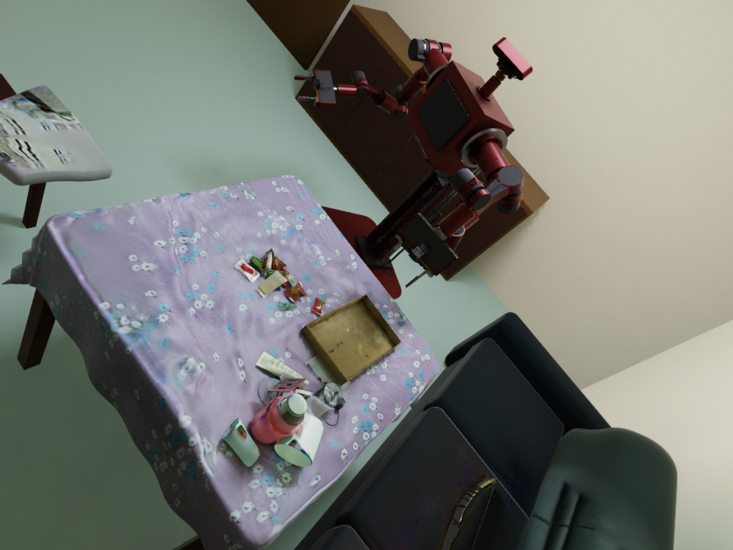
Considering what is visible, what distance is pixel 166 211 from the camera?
1336mm

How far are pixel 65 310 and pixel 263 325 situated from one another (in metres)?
0.488

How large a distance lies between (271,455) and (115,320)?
0.482m

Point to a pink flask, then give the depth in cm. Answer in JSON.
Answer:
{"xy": [272, 415], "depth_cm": 107.0}

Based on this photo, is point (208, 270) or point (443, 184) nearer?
point (208, 270)

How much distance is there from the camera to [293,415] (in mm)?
1032

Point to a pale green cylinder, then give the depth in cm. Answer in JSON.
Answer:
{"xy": [245, 445], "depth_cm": 106.0}

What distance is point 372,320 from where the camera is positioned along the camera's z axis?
63.15 inches

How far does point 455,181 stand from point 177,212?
0.796 metres

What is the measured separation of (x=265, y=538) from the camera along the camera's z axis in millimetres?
1013

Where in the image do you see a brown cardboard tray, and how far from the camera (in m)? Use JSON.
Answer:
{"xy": [355, 339], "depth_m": 1.502}

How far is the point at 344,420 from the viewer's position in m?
1.313

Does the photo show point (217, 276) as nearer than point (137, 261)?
No

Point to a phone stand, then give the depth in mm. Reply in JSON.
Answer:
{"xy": [268, 392], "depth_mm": 1213}

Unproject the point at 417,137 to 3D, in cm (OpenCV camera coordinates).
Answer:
(20.4, -54.5, 187.4)

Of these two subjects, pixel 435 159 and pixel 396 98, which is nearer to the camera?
pixel 435 159

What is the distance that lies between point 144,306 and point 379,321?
0.747 metres

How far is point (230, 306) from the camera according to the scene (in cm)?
129.8

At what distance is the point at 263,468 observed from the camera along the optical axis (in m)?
1.100

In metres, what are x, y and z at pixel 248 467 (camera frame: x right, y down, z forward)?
(-0.270, 0.441, 1.082)

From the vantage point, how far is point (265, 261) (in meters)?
1.432

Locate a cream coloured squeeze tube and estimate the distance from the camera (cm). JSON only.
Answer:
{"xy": [268, 363], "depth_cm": 125.5}

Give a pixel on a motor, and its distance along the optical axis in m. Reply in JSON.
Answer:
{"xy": [326, 393], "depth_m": 1.259}
